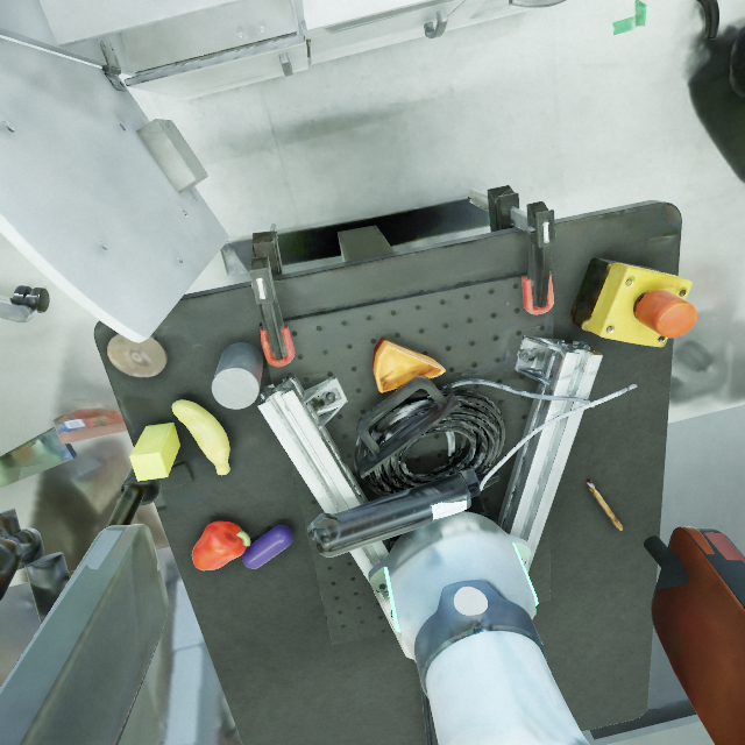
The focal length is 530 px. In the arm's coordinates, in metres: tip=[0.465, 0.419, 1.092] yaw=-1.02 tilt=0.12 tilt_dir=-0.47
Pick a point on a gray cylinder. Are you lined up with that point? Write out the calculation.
Gray cylinder: pixel (234, 373)
Where the gripper would land: (321, 168)
Gap right in the image ~ -0.097 m
Gap up in the image ~ -0.134 m
Image right, in the arm's axes = (cos(yaw), sin(yaw)) = (cos(-1.02), sin(-1.02)) = (0.523, -0.852)
Image up, in the arm's axes = (-sin(yaw), cos(yaw)) = (0.852, 0.523)
Move = gap right * image right + gap up * image up = -0.097 * (0.523, -0.852) + (-0.134) * (0.852, 0.523) = (-0.165, 0.013) m
New position = tip + move = (0.465, 0.419) + (-0.165, 0.013) = (0.300, 0.432) m
Length of the move = sqrt((-0.165)**2 + 0.013**2) = 0.166 m
Lined up (within 0.02 m)? 0.166 >= 0.02, so no
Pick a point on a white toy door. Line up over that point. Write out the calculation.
White toy door: pixel (92, 240)
Where the gripper would land: (321, 168)
Gap right in the image ~ -0.188 m
Gap up in the image ~ -0.009 m
Image right, in the arm's axes = (cos(yaw), sin(yaw)) = (cos(-1.02), sin(-1.02)) = (0.523, -0.852)
Image up, in the arm's axes = (-sin(yaw), cos(yaw)) = (0.852, 0.523)
Move = gap right * image right + gap up * image up = -0.188 * (0.523, -0.852) + (-0.009) * (0.852, 0.523) = (-0.106, 0.155) m
New position = tip + move = (0.465, 0.419) + (-0.106, 0.155) = (0.359, 0.574) m
Length of the move = sqrt((-0.106)**2 + 0.155**2) = 0.188 m
Lined up before the move (within 0.02 m)? 0.188 >= 0.02, so no
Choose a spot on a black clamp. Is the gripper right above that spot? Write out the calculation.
Black clamp: pixel (537, 218)
Where the gripper would land: (321, 168)
Gap right in the image ~ 0.181 m
Gap up in the image ~ -0.005 m
Image right, in the arm's axes = (cos(yaw), sin(yaw)) = (cos(-1.02), sin(-1.02)) = (0.523, -0.852)
Image up, in the arm's axes = (-sin(yaw), cos(yaw)) = (0.852, 0.523)
Move = gap right * image right + gap up * image up = 0.181 * (0.523, -0.852) + (-0.005) * (0.852, 0.523) = (0.090, -0.157) m
New position = tip + move = (0.465, 0.419) + (0.090, -0.157) = (0.555, 0.262) m
Length of the move = sqrt(0.090**2 + (-0.157)**2) = 0.181 m
Lined up (within 0.02 m)? 0.181 >= 0.02, so no
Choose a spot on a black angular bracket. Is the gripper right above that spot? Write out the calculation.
Black angular bracket: pixel (423, 425)
Where the gripper would land: (321, 168)
Gap right in the image ~ 0.080 m
Gap up in the image ~ -0.200 m
Image right, in the arm's axes = (cos(yaw), sin(yaw)) = (cos(-1.02), sin(-1.02)) = (0.523, -0.852)
Image up, in the arm's axes = (-sin(yaw), cos(yaw)) = (0.852, 0.523)
Move = gap right * image right + gap up * image up = 0.080 * (0.523, -0.852) + (-0.200) * (0.852, 0.523) = (-0.129, -0.173) m
New position = tip + move = (0.465, 0.419) + (-0.129, -0.173) = (0.336, 0.246) m
Length of the move = sqrt((-0.129)**2 + (-0.173)**2) = 0.216 m
Lined up (within 0.02 m)? 0.216 >= 0.02, so no
